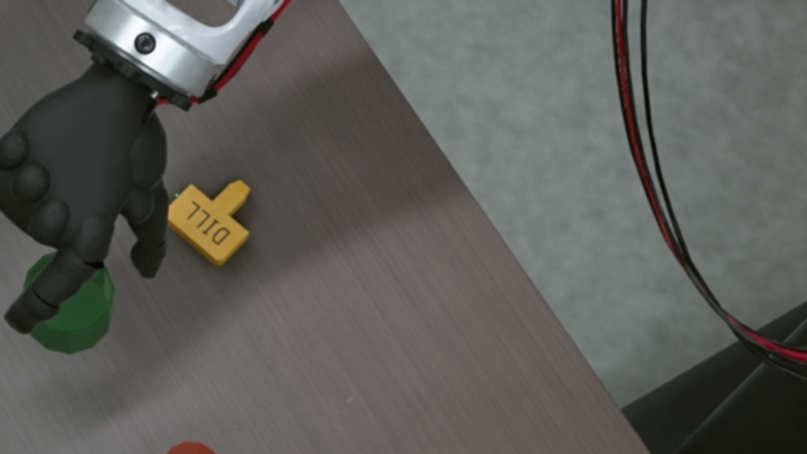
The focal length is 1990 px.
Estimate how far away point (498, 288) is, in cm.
135.1
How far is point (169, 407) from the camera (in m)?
1.293
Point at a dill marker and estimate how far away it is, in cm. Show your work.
Location: (205, 223)
Endpoints: (189, 243), (242, 182)
Apparent size = √((242 - 189)² + (243 - 182)²) = 81 px
Real size ≈ 5.7 cm
Distance from the camera = focal length × real size / apparent size = 1990 × 5.7 / 81 = 140.0 cm
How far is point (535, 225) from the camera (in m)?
2.196
